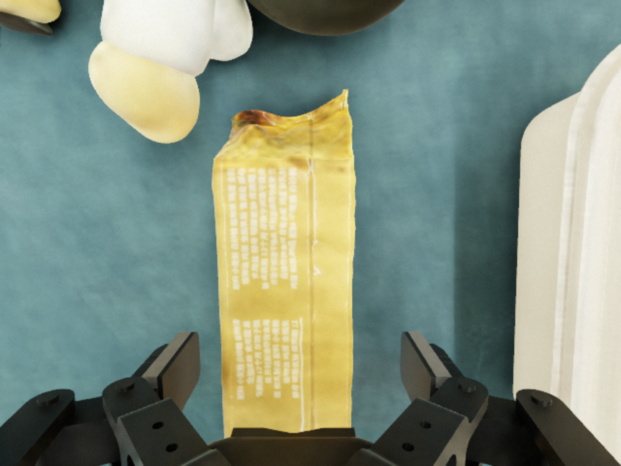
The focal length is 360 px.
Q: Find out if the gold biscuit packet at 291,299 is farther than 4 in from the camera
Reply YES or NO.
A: YES.
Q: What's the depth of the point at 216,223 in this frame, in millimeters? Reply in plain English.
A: Seen from the camera, the point at 216,223 lies at a depth of 127 mm.
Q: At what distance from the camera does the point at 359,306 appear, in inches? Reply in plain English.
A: Looking through the camera, the point at 359,306 is about 7.1 in away.
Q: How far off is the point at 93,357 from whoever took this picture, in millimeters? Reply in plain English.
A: From where the picture was taken, the point at 93,357 is about 188 mm away.
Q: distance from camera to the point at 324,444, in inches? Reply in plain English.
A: From where the picture was taken, the point at 324,444 is about 3.3 in away.
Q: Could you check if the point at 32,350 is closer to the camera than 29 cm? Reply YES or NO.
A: YES.
